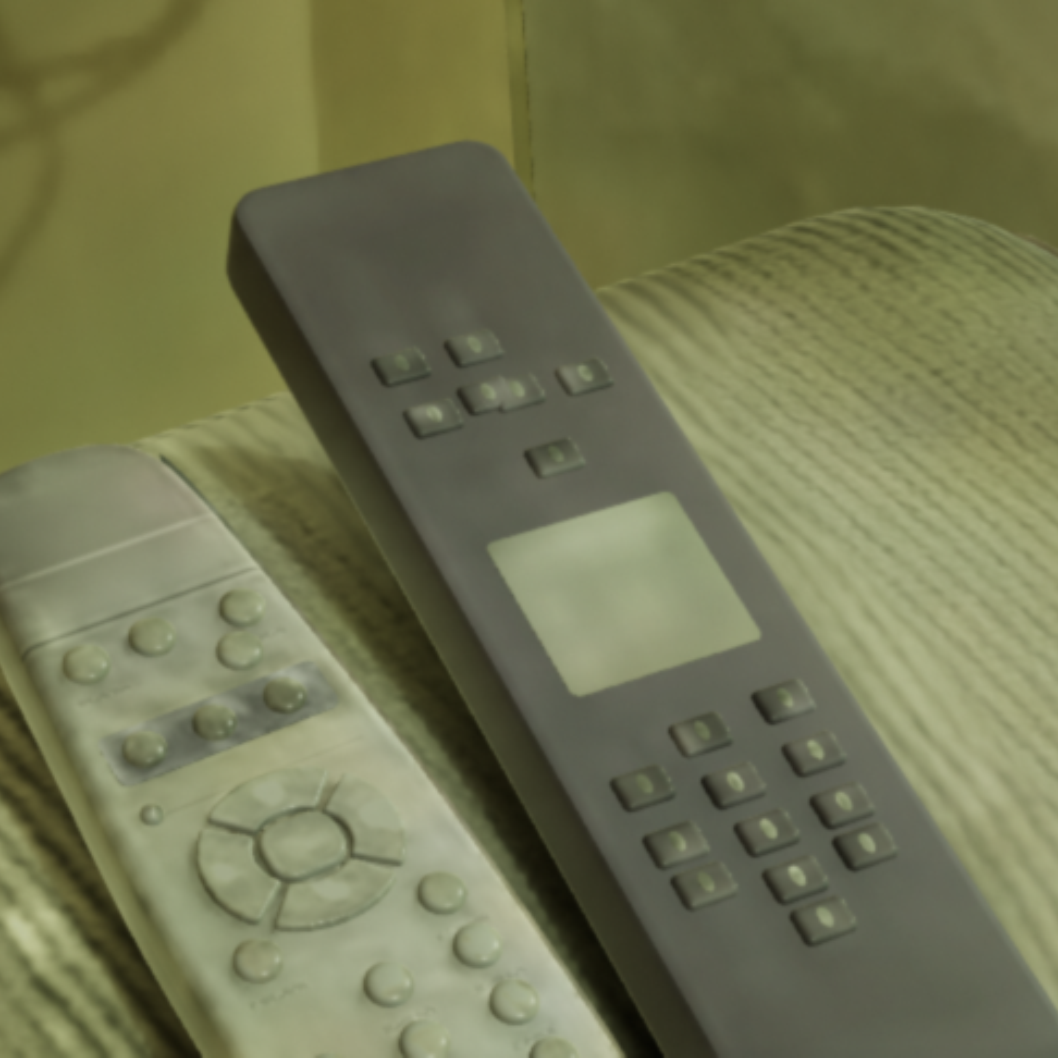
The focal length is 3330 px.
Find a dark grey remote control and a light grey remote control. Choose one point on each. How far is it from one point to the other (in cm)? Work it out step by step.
Dark grey remote control: at (641, 710), depth: about 49.6 cm
Light grey remote control: at (140, 669), depth: about 48.8 cm
Gap across the image: about 7.4 cm
Depth gap = 49.6 - 48.8 = 0.8 cm
Distance = sqrt(gap across the image^2 + depth gap^2) = sqrt(7.4^2 + 0.8^2) = 7.4 cm
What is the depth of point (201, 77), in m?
1.074
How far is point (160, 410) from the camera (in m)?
1.144
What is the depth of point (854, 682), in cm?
53.3
